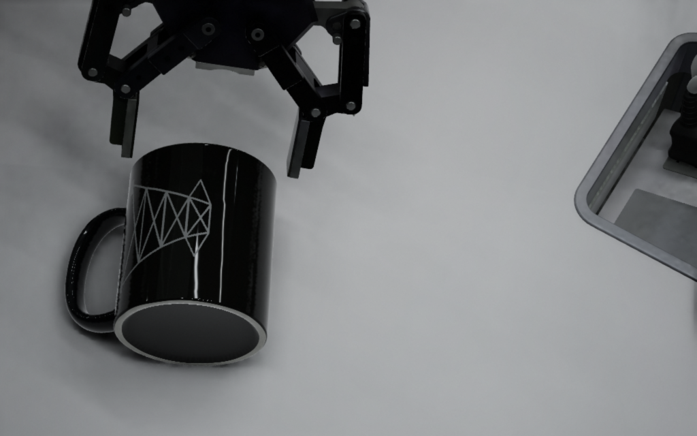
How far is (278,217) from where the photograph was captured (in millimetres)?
986

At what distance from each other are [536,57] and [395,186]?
13.1 centimetres

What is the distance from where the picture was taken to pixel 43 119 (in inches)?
39.88

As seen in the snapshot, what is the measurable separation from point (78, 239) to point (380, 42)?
0.23 m

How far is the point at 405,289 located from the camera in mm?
966

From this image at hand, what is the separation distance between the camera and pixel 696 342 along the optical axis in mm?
958

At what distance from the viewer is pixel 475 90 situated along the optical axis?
1036mm

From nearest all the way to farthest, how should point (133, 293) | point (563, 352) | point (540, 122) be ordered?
point (133, 293), point (563, 352), point (540, 122)

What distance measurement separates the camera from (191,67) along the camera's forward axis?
103.6 centimetres

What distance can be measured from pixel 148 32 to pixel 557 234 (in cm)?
28.4

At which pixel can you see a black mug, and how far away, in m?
(222,313), 0.882 m

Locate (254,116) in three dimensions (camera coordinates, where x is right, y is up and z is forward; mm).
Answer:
(-57, 62, 1020)

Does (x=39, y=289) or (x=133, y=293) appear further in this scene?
(x=39, y=289)

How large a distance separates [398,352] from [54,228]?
213mm

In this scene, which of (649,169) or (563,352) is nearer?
(563,352)

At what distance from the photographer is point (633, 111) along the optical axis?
1.03m

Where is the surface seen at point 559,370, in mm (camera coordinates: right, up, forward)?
(119, -86, 945)

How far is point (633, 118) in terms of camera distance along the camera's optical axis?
1029mm
